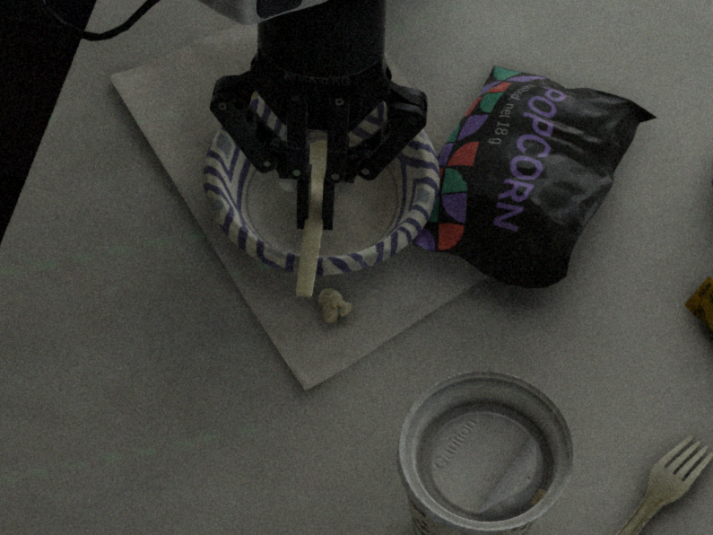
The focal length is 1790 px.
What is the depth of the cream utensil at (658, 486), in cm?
104.4
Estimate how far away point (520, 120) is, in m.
1.173
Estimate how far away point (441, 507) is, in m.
0.938
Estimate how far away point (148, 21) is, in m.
1.266
